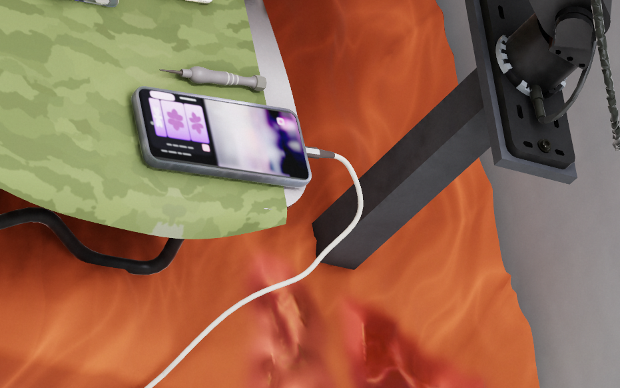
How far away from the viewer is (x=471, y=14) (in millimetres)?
2536

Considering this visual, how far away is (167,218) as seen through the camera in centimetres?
239.6

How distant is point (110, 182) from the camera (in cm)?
236.7

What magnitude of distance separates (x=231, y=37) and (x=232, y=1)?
4.2 cm

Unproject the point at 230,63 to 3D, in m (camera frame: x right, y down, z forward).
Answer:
(-0.072, -0.120, 2.523)

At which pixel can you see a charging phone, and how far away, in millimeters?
[252, 150], 2461 millimeters

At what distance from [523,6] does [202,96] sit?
32.1cm

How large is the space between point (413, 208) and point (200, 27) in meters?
0.292

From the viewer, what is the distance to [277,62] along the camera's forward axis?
256.0cm

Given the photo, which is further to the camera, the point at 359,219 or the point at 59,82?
the point at 359,219

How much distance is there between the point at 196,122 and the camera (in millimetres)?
2441

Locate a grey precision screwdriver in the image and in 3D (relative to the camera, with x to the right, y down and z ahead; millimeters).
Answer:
(193, 76), at (-104, -105, 2470)

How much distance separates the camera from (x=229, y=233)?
7.992ft

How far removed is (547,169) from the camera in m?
2.472

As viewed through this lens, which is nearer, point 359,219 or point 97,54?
point 97,54

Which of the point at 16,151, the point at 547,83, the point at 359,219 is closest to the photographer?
the point at 16,151

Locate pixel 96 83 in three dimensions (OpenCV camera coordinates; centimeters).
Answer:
(-18.7, -9.7, 241.9)

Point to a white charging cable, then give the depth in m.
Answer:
(314, 263), 2.566 m

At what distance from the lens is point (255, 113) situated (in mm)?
2488

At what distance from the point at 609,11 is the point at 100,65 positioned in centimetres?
44.9
